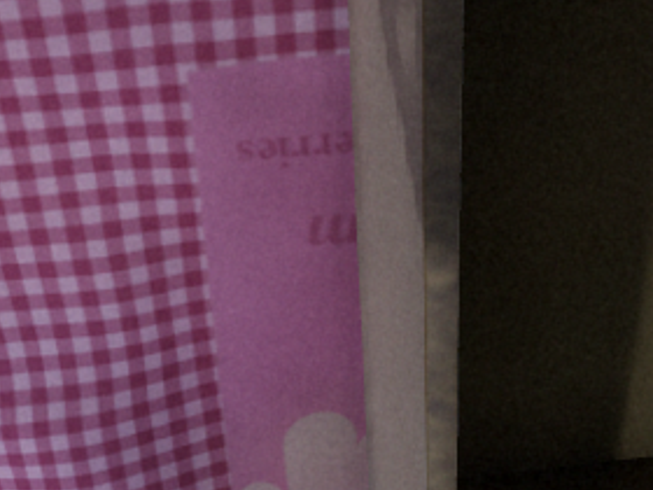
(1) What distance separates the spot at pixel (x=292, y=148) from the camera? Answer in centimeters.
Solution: 28.5
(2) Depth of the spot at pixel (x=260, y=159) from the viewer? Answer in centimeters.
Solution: 28.6
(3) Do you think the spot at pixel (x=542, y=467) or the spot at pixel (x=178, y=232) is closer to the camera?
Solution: spot at pixel (x=178, y=232)
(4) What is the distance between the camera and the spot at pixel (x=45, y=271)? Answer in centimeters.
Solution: 29.9
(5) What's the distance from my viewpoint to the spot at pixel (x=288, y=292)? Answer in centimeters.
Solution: 30.9
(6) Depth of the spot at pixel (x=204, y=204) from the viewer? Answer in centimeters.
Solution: 29.2
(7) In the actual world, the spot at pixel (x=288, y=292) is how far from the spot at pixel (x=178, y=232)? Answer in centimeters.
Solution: 3.2
